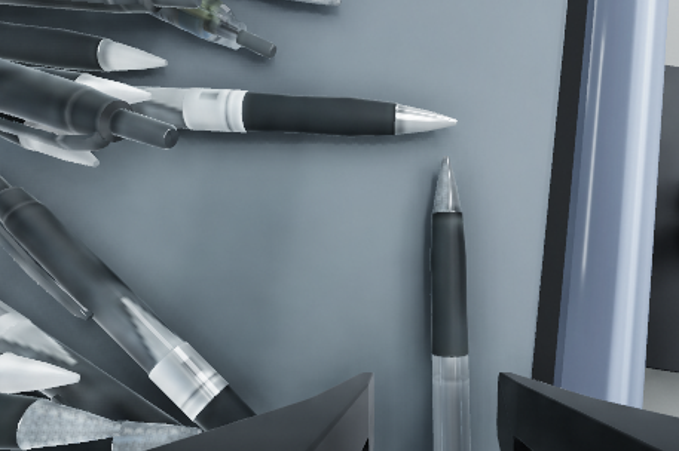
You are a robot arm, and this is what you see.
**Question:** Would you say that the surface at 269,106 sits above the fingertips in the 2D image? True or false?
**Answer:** True

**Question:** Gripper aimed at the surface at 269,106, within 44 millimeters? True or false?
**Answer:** False

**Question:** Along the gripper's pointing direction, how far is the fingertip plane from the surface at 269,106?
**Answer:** 2.7 centimeters

